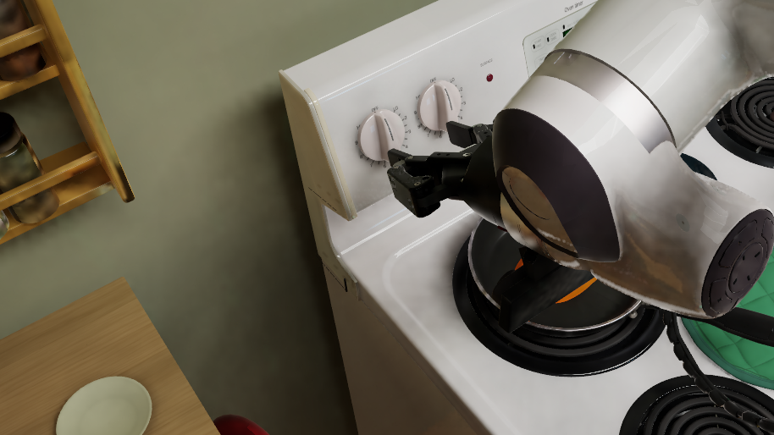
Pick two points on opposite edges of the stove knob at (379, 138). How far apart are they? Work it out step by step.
Real size ~ 5.2 cm
Endpoints: (372, 159), (389, 110)
Size in pixels = sqrt((389 - 372)**2 + (159 - 110)**2) = 52 px
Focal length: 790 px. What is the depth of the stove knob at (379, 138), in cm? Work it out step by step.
Depth = focal length * real size / size in pixels = 790 * 5.2 / 52 = 79.0 cm
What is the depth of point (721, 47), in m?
0.423
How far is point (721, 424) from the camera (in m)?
0.778
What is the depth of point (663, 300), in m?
0.463
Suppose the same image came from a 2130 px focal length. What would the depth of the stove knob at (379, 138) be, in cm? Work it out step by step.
Depth = focal length * real size / size in pixels = 2130 * 5.2 / 52 = 213.0 cm
